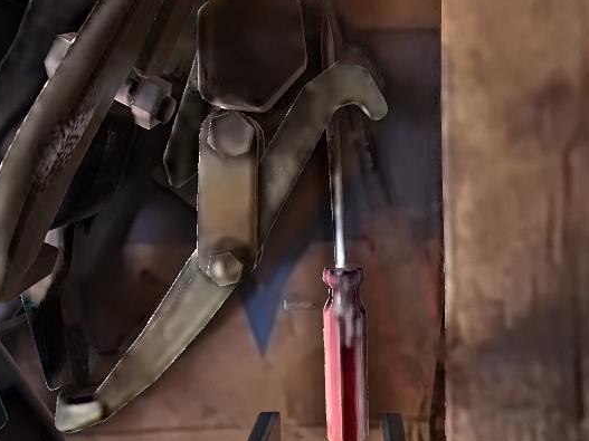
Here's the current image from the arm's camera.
1. The red screwdriver at pixel (x=347, y=392): more than 0.3 meters from the lens or not?
No
2. What's the camera's distance to the surface at (x=59, y=335) (m)?
0.190
3. Estimate depth: the surface at (x=568, y=140). Answer in m.
0.140
4. What depth does the camera see the surface at (x=246, y=313) at (m)?
0.208
5. Distance of the surface at (x=349, y=342) relative to the red screwdriver at pixel (x=347, y=392) (m)?
0.024
